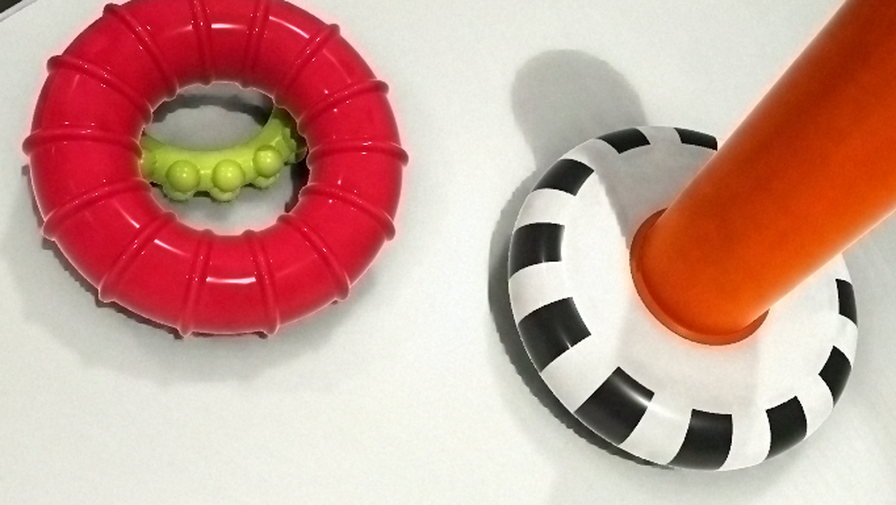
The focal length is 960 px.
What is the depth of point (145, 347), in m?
0.247
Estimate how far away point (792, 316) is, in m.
0.269
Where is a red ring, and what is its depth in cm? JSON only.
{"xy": [70, 172], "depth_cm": 22.6}
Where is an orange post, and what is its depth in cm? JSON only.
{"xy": [691, 337], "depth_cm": 25.8}
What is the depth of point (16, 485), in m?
0.226
